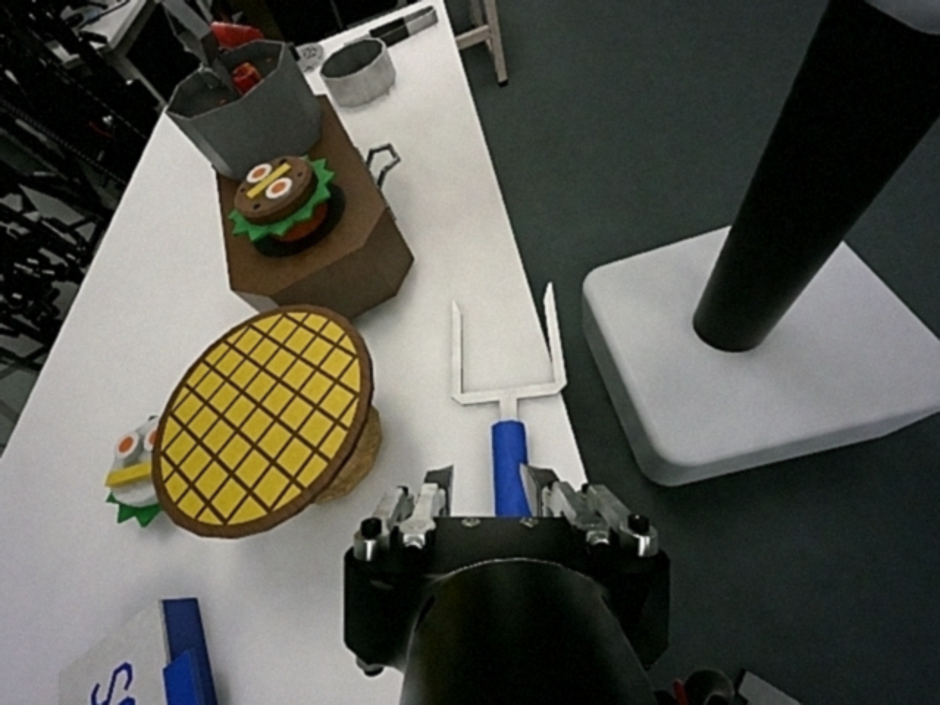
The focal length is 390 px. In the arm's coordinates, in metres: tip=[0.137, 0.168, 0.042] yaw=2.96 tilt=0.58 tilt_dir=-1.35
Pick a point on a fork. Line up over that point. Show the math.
Fork: pixel (504, 444)
Where the gripper would land: (500, 482)
Offset right in the picture ≈ 0.004 m
Offset up in the picture ≈ 0.026 m
Picture right, in the arm's axes = (cos(yaw), sin(yaw)) = (cos(2.96), sin(2.96)) = (-0.984, 0.181)
Picture up, in the arm's axes = (-sin(yaw), cos(yaw)) = (-0.181, -0.984)
Move = offset right × picture right + offset up × picture up = 0.004 × (-0.984, 0.181) + 0.026 × (-0.181, -0.984) = (-0.009, -0.025) m
New position = tip + move = (0.137, 0.168) + (-0.009, -0.025) = (0.128, 0.143) m
Length of the move = √((-0.009)² + (-0.025)²) = 0.027 m
Lined up before the move (within 0.02 m)? 0.027 ≥ 0.02, so no
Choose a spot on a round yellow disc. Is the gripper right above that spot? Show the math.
Round yellow disc: pixel (266, 382)
Where the gripper would land: (500, 482)
Offset right in the picture ≈ -0.147 m
Offset up in the picture ≈ 0.063 m
Picture right, in the arm's axes = (cos(yaw), sin(yaw)) = (cos(2.96), sin(2.96)) = (-0.984, 0.181)
Picture up, in the arm's axes = (-sin(yaw), cos(yaw)) = (-0.181, -0.984)
Move = offset right × picture right + offset up × picture up = -0.147 × (-0.984, 0.181) + 0.063 × (-0.181, -0.984) = (0.133, -0.089) m
New position = tip + move = (0.137, 0.168) + (0.133, -0.089) = (0.270, 0.079) m
Length of the move = √(0.133² + (-0.089)²) = 0.160 m
Lined up (within 0.02 m)? 0.160 ≥ 0.02, so no
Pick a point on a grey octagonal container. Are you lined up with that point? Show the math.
Grey octagonal container: pixel (279, 107)
Where the gripper would land: (500, 482)
Offset right in the picture ≈ -0.190 m
Offset up in the picture ≈ 0.359 m
Picture right, in the arm's axes = (cos(yaw), sin(yaw)) = (cos(2.96), sin(2.96)) = (-0.984, 0.181)
Picture up, in the arm's axes = (-sin(yaw), cos(yaw)) = (-0.181, -0.984)
Move = offset right × picture right + offset up × picture up = -0.190 × (-0.984, 0.181) + 0.359 × (-0.181, -0.984) = (0.122, -0.388) m
New position = tip + move = (0.137, 0.168) + (0.122, -0.388) = (0.259, -0.220) m
Length of the move = √(0.122² + (-0.388)²) = 0.407 m
Lined up (within 0.02 m)? 0.407 ≥ 0.02, so no
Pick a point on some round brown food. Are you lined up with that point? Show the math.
Round brown food: pixel (262, 194)
Where the gripper would land: (500, 482)
Offset right in the picture ≈ -0.182 m
Offset up in the picture ≈ 0.236 m
Picture right, in the arm's axes = (cos(yaw), sin(yaw)) = (cos(2.96), sin(2.96)) = (-0.984, 0.181)
Picture up, in the arm's axes = (-sin(yaw), cos(yaw)) = (-0.181, -0.984)
Move = offset right × picture right + offset up × picture up = -0.182 × (-0.984, 0.181) + 0.236 × (-0.181, -0.984) = (0.136, -0.265) m
New position = tip + move = (0.137, 0.168) + (0.136, -0.265) = (0.273, -0.097) m
Length of the move = √(0.136² + (-0.265)²) = 0.298 m
Lined up (within 0.02 m)? 0.298 ≥ 0.02, so no
